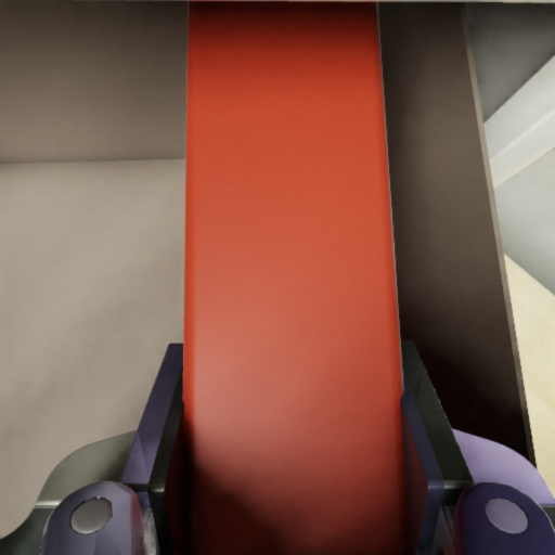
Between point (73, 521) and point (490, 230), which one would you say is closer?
point (73, 521)

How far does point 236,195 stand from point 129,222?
0.264 metres

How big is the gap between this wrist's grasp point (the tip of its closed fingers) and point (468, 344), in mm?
56

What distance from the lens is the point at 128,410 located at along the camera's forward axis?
0.312 m

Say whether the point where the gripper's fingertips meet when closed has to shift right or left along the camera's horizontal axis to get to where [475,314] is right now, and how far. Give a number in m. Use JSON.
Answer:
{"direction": "right", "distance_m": 0.050}

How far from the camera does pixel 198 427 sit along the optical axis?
0.082 metres

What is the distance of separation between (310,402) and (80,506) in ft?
0.127

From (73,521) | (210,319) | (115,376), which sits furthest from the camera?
(115,376)

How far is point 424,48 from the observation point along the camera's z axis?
0.493 feet

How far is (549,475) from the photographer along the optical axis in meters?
0.695

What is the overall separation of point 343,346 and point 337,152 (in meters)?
0.037

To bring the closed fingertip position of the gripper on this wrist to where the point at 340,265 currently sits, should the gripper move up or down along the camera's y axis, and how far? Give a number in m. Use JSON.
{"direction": "up", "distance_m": 0.024}

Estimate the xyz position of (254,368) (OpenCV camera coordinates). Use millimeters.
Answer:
(-4, 16, 84)

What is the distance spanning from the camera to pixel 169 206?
0.339 metres

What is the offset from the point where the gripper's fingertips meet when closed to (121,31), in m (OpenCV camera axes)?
(-0.072, -0.131, 0.104)

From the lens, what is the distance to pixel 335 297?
8.7cm

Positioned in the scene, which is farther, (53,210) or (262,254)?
(53,210)

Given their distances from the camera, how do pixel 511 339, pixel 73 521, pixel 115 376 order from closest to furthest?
pixel 73 521
pixel 511 339
pixel 115 376

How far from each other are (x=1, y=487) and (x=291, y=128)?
1.025ft

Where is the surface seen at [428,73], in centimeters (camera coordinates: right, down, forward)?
(4.7, -6.3, 14.8)

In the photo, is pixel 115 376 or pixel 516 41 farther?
pixel 115 376

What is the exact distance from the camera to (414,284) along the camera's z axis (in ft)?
0.553

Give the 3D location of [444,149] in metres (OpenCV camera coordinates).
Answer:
(0.049, -0.038, 0.140)

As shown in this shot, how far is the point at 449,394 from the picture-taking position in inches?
5.75

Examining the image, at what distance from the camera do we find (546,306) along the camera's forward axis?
74.0cm

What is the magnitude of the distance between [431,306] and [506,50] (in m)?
0.080

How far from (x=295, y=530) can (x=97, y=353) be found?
0.875ft
